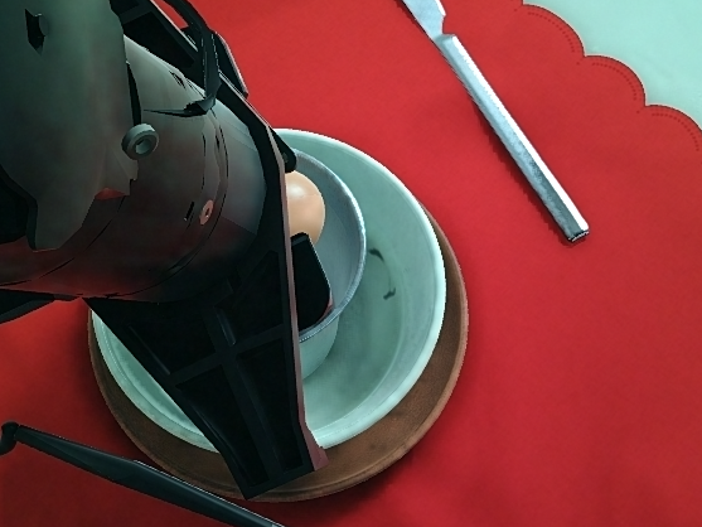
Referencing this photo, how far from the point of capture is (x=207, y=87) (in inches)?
8.75

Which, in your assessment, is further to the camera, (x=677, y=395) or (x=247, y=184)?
(x=677, y=395)

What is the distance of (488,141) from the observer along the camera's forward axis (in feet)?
1.69

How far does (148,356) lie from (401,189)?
164 mm

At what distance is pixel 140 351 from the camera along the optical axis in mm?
305

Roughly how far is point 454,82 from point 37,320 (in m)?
0.21

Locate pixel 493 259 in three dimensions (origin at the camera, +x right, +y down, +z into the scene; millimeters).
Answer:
(60, -2, 492)

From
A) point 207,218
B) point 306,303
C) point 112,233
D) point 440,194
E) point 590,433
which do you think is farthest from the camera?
point 440,194

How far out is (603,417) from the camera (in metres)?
0.47

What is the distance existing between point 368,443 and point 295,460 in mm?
158

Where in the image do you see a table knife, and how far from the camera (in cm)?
(537, 172), 50.4 cm

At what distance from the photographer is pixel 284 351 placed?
0.30m

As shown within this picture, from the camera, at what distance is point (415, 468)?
0.46 m

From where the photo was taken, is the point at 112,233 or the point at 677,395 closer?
the point at 112,233

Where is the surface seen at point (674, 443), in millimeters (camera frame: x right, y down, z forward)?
(128, 71, 463)

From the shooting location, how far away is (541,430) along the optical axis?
464 millimetres

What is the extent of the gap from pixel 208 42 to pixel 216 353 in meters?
0.10

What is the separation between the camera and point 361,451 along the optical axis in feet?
1.49
